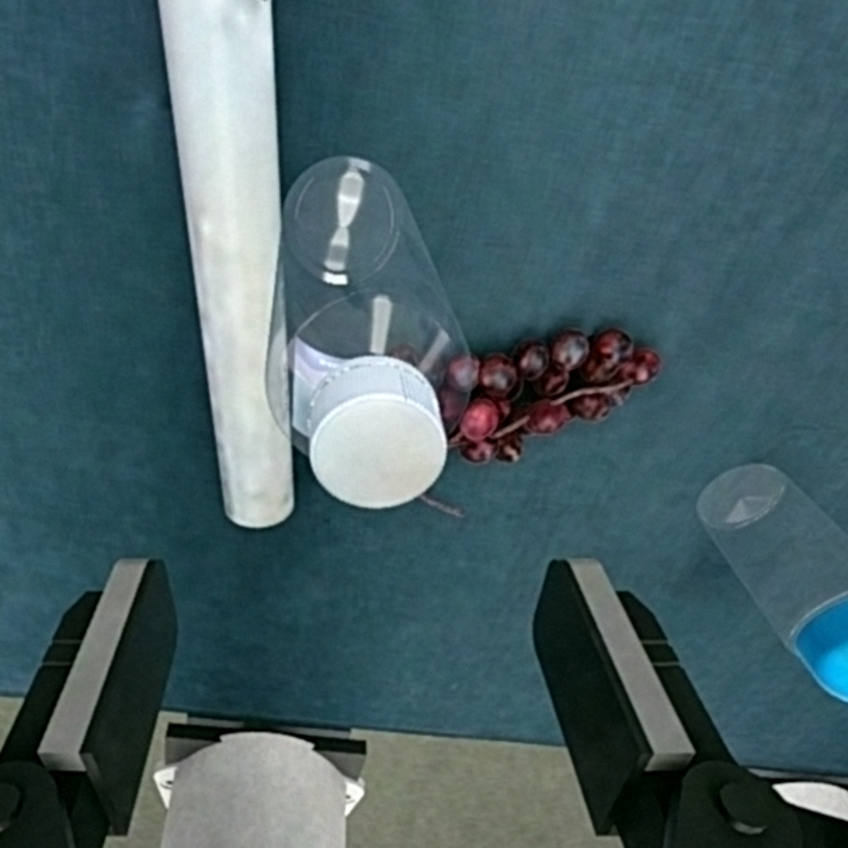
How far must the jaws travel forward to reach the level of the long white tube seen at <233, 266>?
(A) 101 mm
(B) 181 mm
B

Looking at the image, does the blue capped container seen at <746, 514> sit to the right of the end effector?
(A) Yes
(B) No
A

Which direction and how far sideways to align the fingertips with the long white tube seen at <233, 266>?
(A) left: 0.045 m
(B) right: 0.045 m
A

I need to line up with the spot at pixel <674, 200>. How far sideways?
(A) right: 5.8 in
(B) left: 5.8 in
A

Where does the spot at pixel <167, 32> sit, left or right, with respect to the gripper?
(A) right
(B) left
B

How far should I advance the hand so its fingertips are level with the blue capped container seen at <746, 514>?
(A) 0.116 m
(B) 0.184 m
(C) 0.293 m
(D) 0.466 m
B

